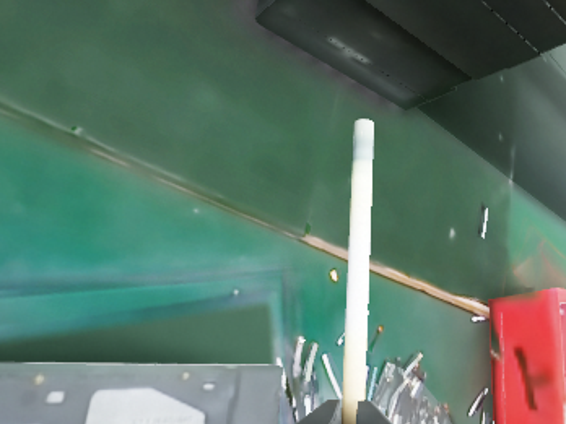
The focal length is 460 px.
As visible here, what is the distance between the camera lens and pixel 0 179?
0.758 feet

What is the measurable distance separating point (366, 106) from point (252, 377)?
0.770ft

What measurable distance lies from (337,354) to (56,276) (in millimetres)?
170

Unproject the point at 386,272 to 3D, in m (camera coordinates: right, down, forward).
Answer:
(0.080, 0.045, 0.345)

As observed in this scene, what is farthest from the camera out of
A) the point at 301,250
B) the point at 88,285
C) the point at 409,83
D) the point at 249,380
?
the point at 409,83

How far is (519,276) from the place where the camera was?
0.441 m

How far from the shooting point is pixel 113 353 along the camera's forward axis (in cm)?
24.3

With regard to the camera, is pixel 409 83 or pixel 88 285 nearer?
pixel 88 285

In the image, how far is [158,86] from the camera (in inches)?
10.79

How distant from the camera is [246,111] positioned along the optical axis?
302mm

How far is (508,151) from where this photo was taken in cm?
46.9

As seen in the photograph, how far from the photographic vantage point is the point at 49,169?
0.791 ft

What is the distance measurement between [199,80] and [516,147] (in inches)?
14.42

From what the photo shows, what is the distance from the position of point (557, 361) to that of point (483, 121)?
24.3cm

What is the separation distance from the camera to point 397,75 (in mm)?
340

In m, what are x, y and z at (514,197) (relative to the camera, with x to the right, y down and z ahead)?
(0.250, -0.016, 0.460)

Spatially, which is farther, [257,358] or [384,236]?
[384,236]

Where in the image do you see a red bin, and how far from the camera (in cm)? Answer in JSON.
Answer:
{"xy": [542, 345], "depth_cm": 35.2}
